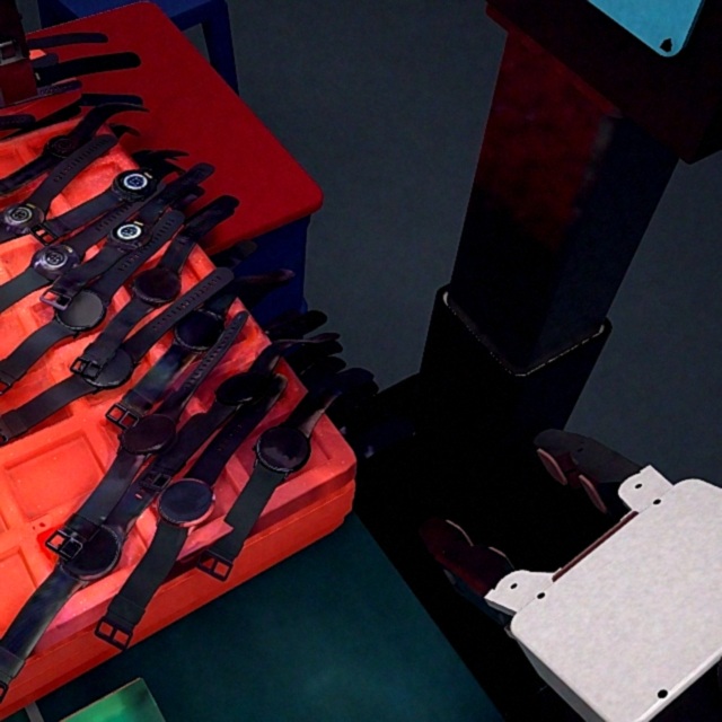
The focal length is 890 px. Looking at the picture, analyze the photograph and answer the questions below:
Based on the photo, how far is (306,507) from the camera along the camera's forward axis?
0.699 meters

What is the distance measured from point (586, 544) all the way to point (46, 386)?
35.67 inches

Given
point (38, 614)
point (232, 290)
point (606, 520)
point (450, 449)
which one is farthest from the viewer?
point (606, 520)

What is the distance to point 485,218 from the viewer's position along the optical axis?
810mm

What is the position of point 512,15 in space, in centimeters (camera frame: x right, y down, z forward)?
(10.9, -24.9, 63.9)

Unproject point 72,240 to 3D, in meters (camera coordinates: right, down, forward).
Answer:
(-0.265, -0.110, 0.816)

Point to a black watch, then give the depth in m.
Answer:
(50, 152), 0.885 m

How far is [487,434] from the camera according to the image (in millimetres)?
967

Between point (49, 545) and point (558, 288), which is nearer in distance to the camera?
point (49, 545)

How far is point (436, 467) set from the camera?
3.675ft

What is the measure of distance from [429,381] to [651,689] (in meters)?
0.611

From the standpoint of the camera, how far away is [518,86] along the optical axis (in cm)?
69.5

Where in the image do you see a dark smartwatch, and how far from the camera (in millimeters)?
(11, 216), 828 millimeters

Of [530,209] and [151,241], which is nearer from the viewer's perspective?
[530,209]

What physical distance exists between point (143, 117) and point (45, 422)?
0.672 metres

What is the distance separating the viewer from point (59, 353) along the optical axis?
2.424 feet

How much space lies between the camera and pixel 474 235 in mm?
837

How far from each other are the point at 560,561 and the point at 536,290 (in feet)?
2.196

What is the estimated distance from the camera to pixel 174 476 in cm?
68.7
